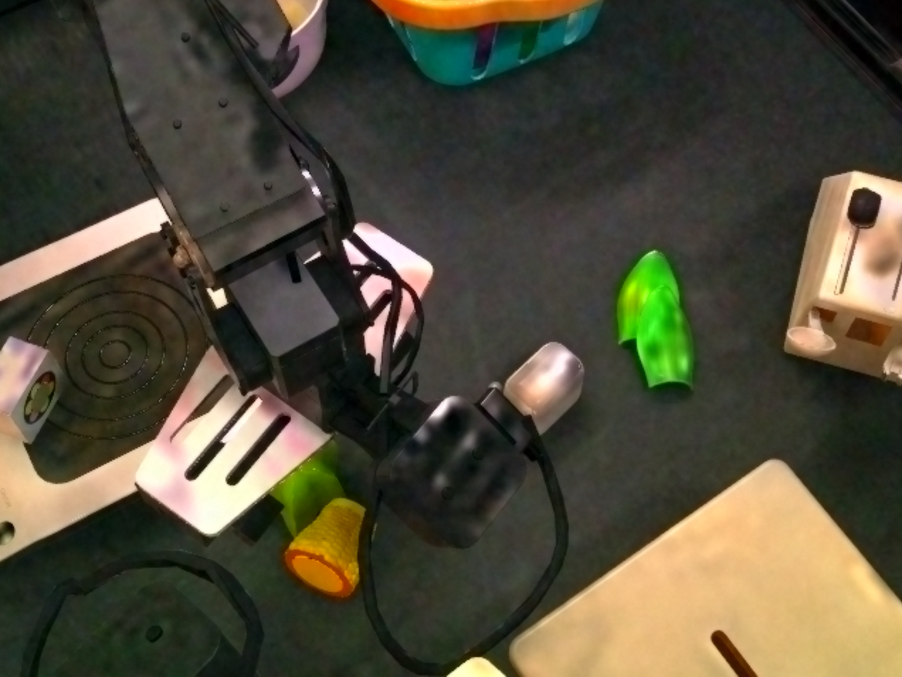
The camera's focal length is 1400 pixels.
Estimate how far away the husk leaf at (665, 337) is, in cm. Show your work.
Real size ≈ 3.2 cm
Opposite edges: (636, 337), (692, 337)
Apparent size = 692 - 636 = 56 px
Depth = focal length * real size / apparent size = 1400 * 3.2 / 56 = 80.0 cm
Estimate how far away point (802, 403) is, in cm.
76.1
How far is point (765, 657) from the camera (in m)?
0.581
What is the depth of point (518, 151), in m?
0.841
